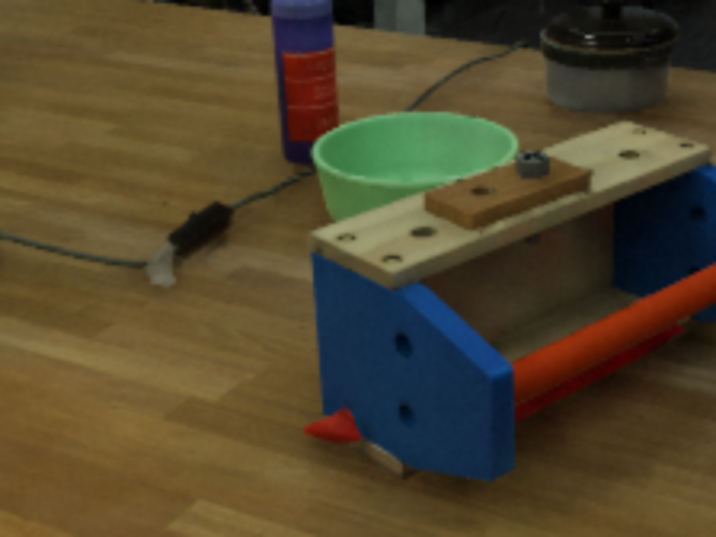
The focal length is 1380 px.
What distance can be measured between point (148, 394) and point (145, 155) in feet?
1.371

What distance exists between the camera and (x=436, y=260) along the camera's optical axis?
0.695 metres

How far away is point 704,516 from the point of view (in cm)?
68.3

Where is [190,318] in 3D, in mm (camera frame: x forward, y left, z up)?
(917, 109, -32)

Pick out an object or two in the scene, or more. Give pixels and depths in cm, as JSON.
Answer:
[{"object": "wooden block", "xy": [490, 193], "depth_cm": 74.7}, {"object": "black pot lid", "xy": [576, 27], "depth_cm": 123.2}, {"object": "grey pot", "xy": [570, 81], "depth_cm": 124.0}, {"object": "wooden toy", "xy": [426, 298], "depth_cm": 67.9}, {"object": "blue bottle", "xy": [302, 78], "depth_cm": 112.7}]

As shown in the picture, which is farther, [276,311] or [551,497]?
[276,311]

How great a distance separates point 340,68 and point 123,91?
21.7 cm

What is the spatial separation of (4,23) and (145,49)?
8.85 inches

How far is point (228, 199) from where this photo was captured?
1101 millimetres

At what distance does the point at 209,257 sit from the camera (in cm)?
100.3

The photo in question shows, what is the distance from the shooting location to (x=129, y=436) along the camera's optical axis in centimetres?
78.8

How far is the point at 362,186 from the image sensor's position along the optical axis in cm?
97.9

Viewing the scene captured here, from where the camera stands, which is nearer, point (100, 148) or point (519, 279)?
point (519, 279)

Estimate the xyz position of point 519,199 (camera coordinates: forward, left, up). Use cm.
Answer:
(73.1, -8.6, 3.7)

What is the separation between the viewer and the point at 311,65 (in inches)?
44.22

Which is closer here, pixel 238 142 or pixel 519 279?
pixel 519 279

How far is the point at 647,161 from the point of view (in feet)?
2.612

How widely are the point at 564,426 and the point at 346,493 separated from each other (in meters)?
0.131
